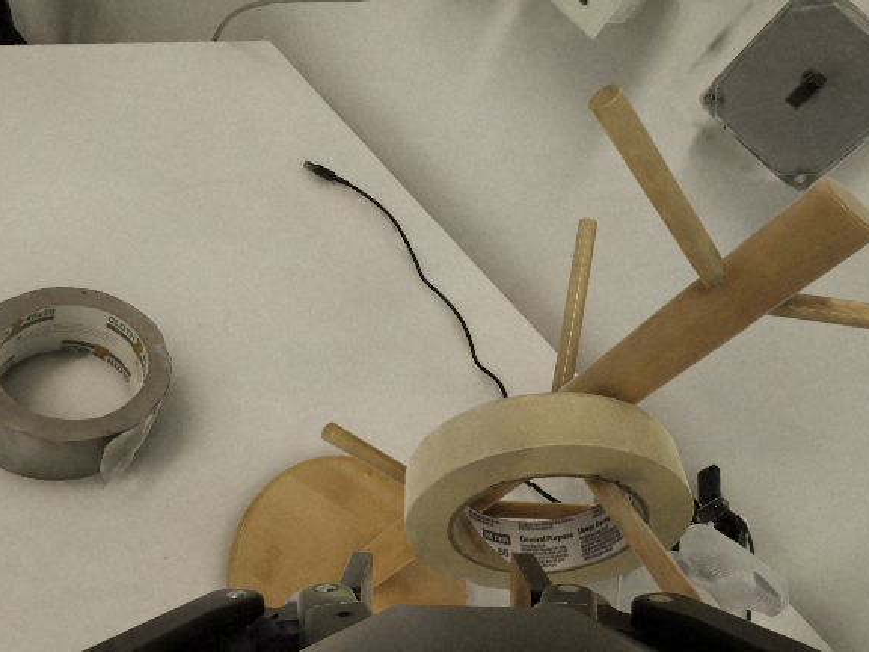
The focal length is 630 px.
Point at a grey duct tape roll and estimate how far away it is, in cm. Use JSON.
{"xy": [142, 352], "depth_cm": 37.9}
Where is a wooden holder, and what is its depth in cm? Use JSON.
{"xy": [747, 270], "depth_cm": 19.5}
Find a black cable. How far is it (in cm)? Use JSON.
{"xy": [316, 171], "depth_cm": 63.3}
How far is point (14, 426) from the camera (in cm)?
31.4
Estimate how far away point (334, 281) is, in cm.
56.2
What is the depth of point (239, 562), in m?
0.365
